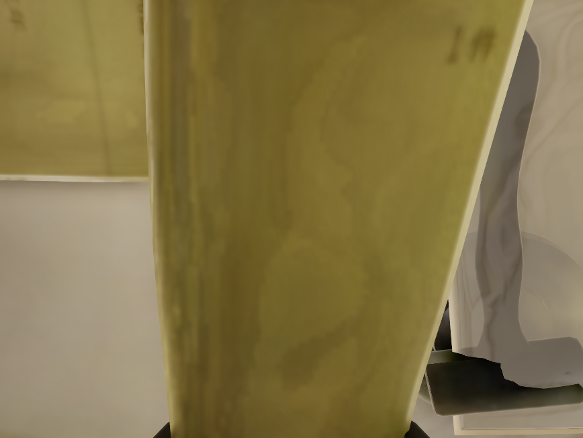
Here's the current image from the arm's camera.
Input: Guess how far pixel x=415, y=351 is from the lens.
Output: 8.2cm.
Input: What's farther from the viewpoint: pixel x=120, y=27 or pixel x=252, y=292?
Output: Pixel x=120, y=27.
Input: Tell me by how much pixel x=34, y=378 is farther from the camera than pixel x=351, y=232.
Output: 9.3cm.
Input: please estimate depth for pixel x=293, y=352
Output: 7.7cm.
